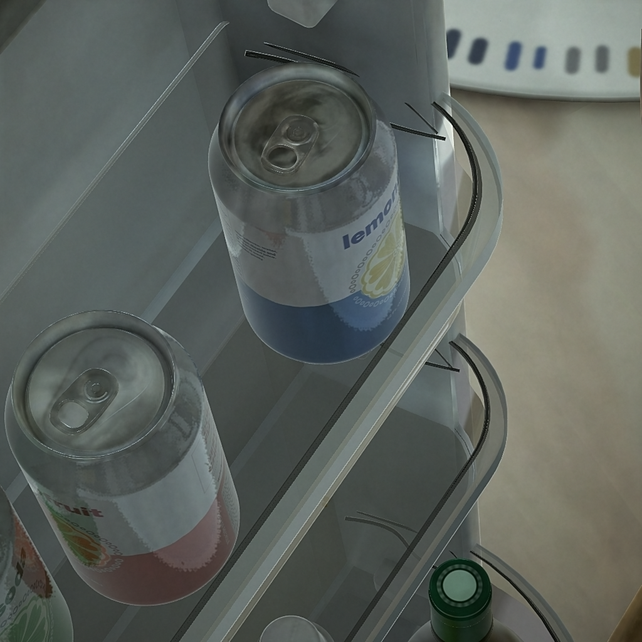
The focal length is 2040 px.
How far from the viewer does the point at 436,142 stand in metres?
0.757

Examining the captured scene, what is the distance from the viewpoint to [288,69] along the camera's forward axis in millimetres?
711

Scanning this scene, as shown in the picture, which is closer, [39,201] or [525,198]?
[39,201]

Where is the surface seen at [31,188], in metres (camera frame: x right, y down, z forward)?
(-0.099, -0.045, 0.697)

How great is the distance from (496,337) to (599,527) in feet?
0.733

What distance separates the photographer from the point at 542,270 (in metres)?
2.040

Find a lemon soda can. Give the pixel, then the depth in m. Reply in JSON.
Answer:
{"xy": [291, 143], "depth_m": 0.698}

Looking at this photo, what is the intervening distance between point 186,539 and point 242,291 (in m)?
0.109

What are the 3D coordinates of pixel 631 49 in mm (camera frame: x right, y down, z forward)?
(326, -285, 2150)

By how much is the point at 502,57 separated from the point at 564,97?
8.3 cm

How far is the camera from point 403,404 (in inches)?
38.39

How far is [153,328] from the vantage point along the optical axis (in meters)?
0.660

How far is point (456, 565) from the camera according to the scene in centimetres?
91.2

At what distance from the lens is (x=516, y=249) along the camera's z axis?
2054 mm

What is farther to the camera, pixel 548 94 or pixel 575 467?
pixel 548 94

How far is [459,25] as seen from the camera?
2187 mm

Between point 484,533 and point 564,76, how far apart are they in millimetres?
521
